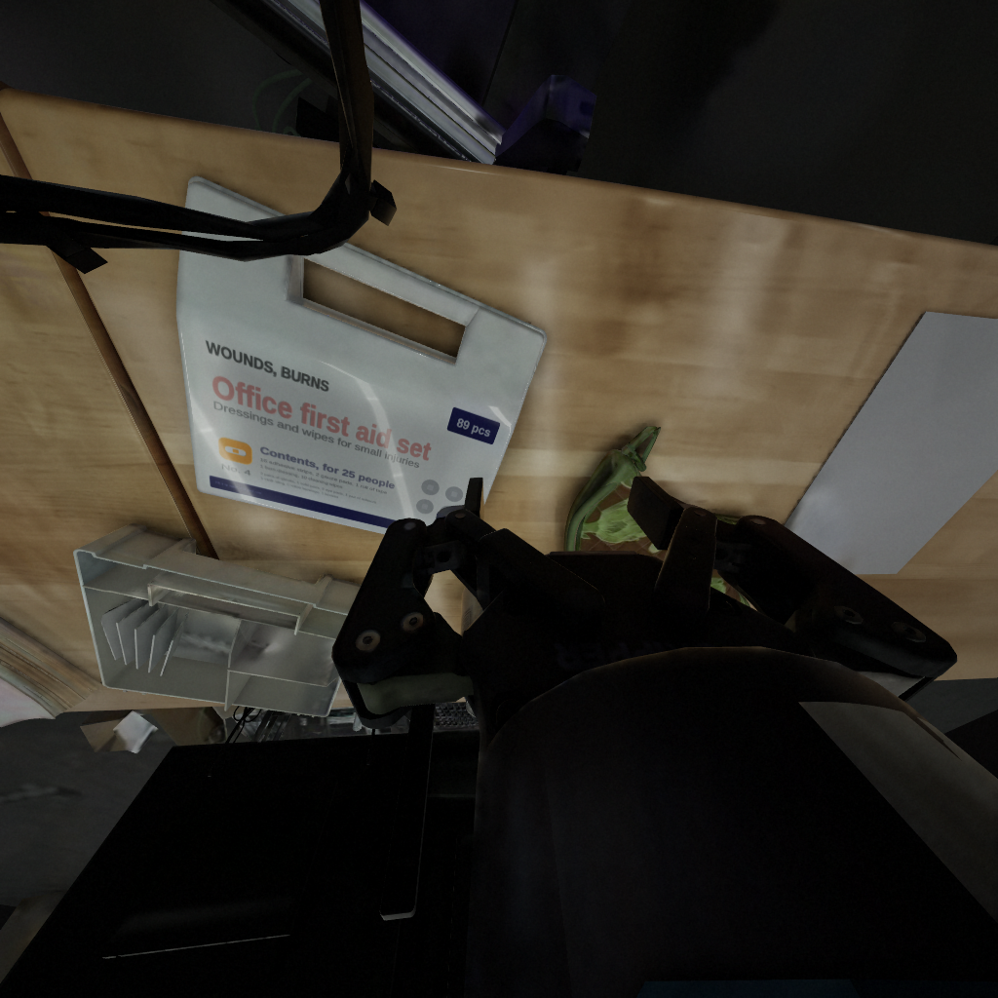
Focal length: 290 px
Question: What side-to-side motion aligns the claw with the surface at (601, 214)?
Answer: right 3.8 centimeters

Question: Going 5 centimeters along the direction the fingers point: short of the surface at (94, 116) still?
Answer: yes

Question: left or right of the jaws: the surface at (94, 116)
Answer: left

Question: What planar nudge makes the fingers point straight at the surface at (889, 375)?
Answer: right 31.7 centimeters, up 4.6 centimeters

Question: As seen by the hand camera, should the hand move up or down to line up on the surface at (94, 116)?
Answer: up

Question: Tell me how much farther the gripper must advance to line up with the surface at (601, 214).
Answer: 10.4 centimeters

